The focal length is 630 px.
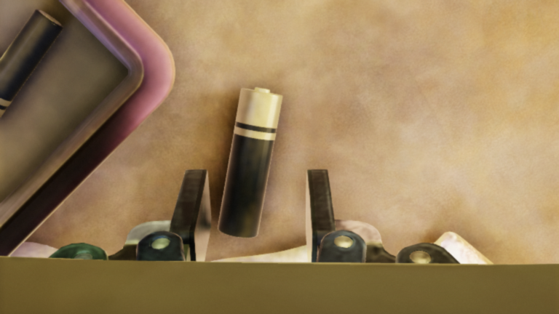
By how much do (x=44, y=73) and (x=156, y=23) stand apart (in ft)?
0.134

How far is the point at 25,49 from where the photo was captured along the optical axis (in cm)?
20.0

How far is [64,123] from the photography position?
213 mm

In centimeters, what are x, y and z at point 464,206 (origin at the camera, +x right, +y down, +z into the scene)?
(6.5, 1.7, 22.4)

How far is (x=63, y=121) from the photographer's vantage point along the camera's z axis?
213 mm

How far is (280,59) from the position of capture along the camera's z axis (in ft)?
0.714

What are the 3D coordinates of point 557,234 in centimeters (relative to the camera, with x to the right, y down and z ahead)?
(9.9, 2.8, 22.5)

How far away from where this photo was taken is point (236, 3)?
21.5 cm

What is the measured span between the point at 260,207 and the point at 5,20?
0.105 m

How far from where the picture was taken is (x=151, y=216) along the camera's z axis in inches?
8.82

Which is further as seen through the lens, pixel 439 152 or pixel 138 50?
pixel 439 152

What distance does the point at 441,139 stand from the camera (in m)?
0.221

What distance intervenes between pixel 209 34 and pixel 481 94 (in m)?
0.096

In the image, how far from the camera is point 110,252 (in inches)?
8.88
